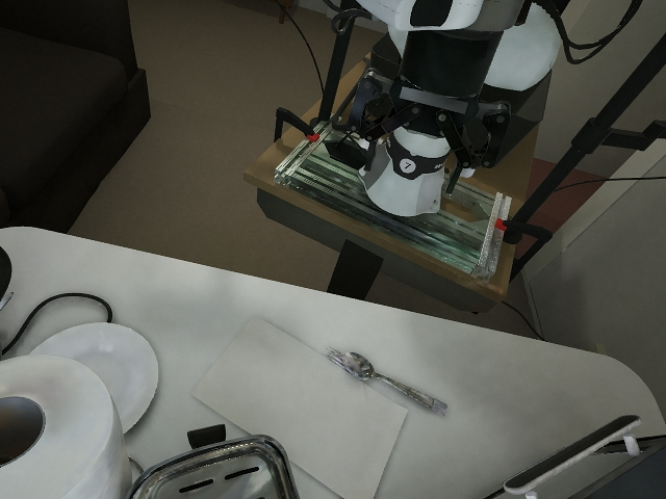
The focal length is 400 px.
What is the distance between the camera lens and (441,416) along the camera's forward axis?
0.622m

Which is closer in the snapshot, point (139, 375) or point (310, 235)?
point (139, 375)

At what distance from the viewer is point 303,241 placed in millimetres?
1753

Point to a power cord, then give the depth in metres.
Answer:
[17,338], 0.542 metres

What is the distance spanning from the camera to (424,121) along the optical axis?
385 mm

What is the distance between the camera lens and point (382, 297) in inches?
65.42

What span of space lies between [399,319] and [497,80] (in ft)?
1.354

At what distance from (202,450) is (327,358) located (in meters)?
0.289

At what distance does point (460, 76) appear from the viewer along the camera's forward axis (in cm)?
32.6

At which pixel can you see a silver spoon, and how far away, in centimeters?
(349, 359), 62.8 centimeters

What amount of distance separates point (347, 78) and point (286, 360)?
3.026 feet

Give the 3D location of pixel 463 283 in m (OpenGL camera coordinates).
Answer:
(0.269, -0.070, -0.830)

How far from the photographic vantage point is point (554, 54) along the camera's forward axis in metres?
0.563

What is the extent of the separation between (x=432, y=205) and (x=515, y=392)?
385 mm

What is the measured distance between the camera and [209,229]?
1681 millimetres

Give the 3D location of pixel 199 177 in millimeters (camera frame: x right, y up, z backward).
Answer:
(-614, 332, -1852)

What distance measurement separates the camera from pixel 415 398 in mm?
619

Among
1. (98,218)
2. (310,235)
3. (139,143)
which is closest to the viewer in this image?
(310,235)

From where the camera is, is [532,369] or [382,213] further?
[382,213]
